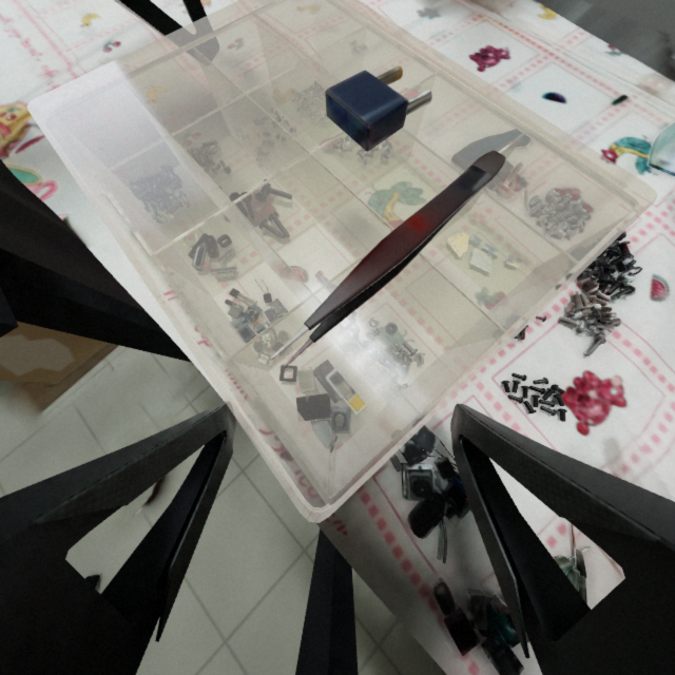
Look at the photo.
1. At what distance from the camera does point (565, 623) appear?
~0.055 m
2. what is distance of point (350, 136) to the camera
~0.096 m
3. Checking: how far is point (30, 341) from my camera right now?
~0.727 m
